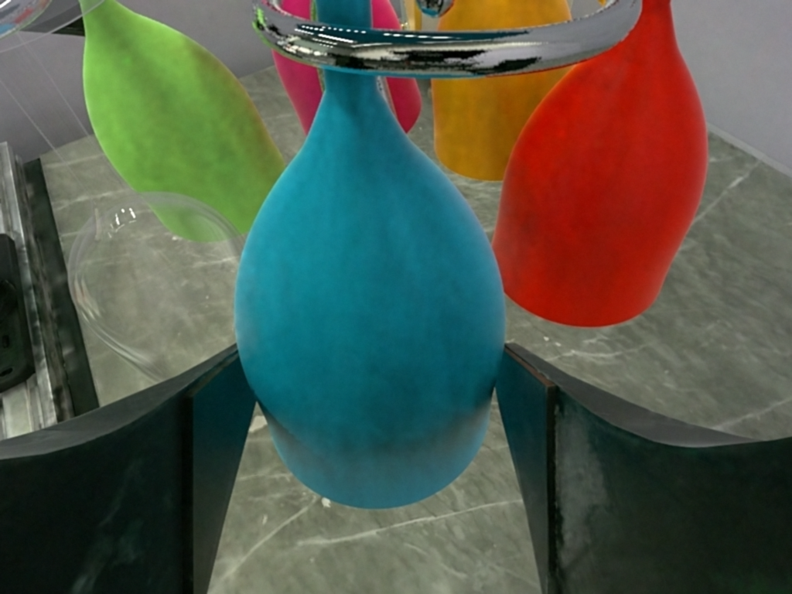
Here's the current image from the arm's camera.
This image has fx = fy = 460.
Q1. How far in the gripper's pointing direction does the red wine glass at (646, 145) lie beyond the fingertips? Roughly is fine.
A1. 5 centimetres

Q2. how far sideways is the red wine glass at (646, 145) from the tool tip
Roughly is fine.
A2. 9 centimetres to the right

